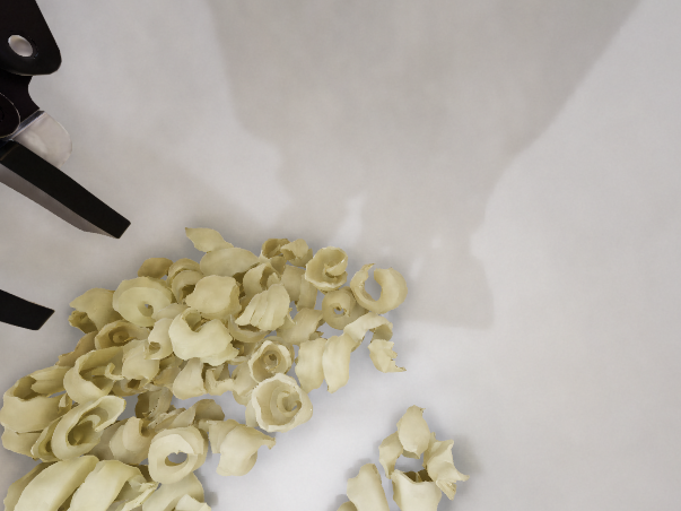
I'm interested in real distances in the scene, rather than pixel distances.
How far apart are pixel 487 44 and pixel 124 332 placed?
16.9 centimetres

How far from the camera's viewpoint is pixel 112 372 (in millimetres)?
127

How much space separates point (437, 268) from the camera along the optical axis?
4.30 inches

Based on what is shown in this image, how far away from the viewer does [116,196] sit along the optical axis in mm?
139

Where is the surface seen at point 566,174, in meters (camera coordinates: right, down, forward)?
(0.052, -0.019, 0.062)

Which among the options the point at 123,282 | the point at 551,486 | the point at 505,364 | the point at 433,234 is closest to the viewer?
the point at 551,486

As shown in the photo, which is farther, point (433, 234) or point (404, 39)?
point (433, 234)

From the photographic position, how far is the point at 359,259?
5.52 inches

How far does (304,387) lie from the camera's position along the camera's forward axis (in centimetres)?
11.6

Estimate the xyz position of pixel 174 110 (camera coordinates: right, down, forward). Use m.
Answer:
(-0.068, -0.061, 0.127)

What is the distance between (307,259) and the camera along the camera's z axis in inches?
5.76

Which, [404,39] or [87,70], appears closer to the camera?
[404,39]

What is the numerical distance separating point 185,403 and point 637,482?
0.159 metres

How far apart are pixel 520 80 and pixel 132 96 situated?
5.52 inches

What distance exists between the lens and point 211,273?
139 mm

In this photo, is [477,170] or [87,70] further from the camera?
[87,70]

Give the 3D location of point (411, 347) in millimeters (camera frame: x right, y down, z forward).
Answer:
(31, 40, 122)

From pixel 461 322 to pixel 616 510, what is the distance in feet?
0.190

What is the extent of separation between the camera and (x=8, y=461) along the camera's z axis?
122 millimetres

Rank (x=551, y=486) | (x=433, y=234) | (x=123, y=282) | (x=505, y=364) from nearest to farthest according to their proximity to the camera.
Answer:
(x=551, y=486)
(x=505, y=364)
(x=433, y=234)
(x=123, y=282)

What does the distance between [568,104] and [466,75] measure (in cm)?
2.9

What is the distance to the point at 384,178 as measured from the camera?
11.4 cm

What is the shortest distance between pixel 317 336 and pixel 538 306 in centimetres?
8.7
